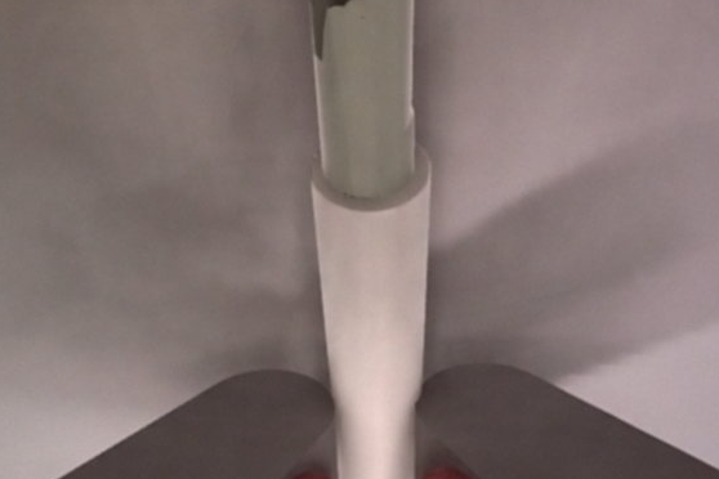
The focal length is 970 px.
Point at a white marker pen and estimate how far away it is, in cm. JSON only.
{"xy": [361, 36], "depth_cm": 8.1}
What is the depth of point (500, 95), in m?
0.112
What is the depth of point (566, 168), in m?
0.121
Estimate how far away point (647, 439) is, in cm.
12.2
